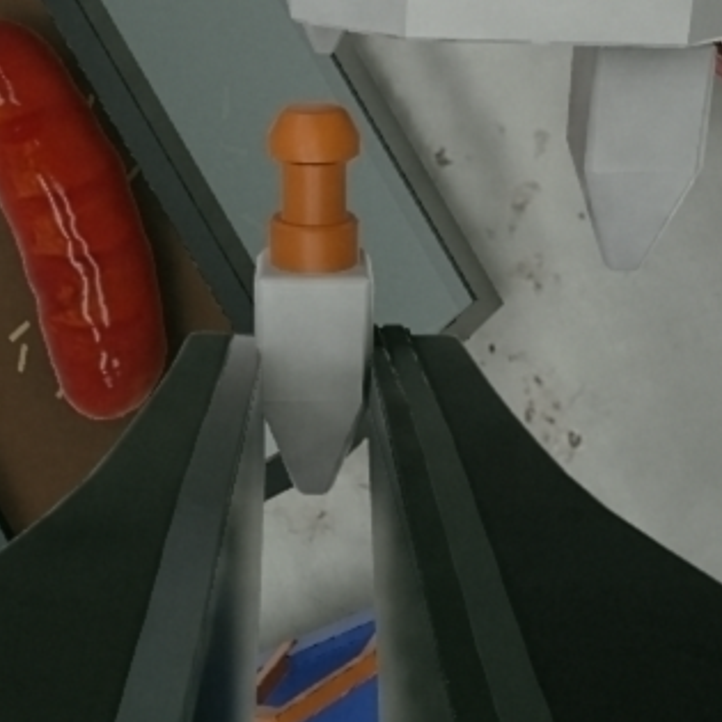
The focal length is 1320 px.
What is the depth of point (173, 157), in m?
0.189
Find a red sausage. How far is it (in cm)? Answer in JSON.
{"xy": [108, 328], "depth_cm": 29.4}
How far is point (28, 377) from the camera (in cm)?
33.2
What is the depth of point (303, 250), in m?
0.099
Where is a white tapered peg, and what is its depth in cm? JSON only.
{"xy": [322, 278], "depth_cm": 9.9}
